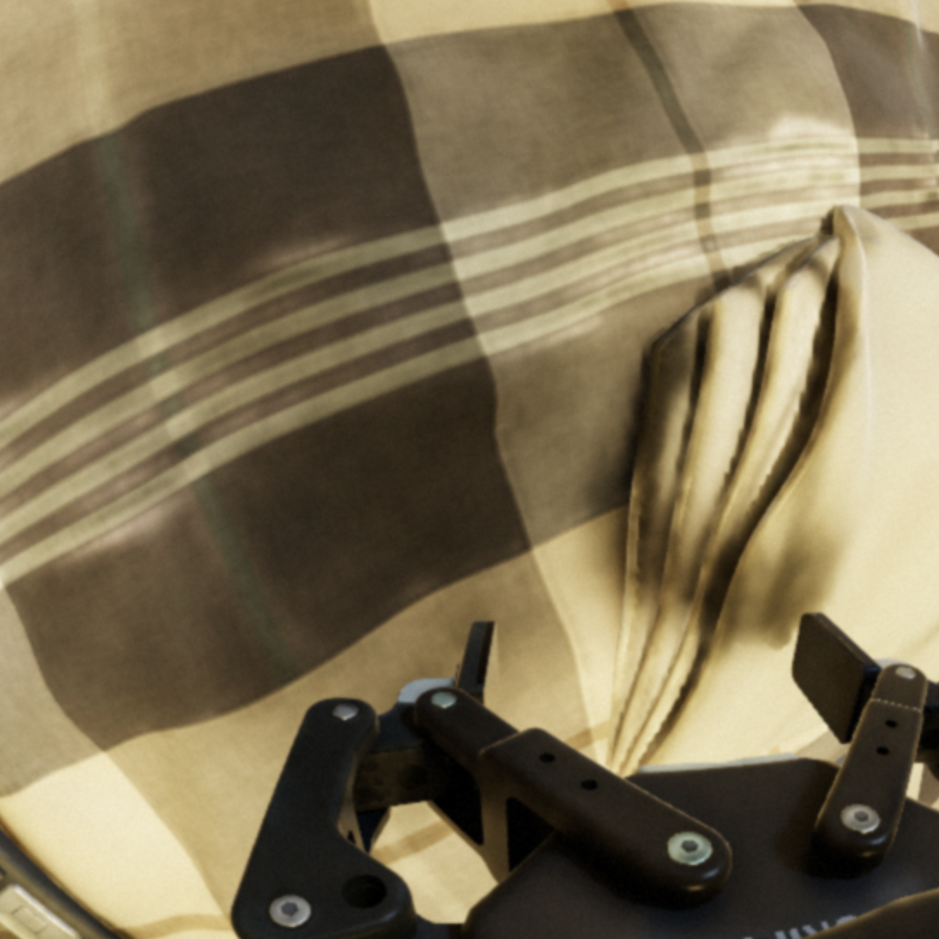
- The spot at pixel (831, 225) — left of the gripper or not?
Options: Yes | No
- No
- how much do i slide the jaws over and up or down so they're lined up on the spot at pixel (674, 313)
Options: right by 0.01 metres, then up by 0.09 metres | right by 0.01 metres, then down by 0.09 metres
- right by 0.01 metres, then up by 0.09 metres
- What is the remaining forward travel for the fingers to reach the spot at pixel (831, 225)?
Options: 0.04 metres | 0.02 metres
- 0.04 metres
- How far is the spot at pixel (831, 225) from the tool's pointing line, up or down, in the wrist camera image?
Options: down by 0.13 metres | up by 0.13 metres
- up by 0.13 metres
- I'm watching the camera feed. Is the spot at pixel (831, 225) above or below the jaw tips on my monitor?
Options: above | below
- above
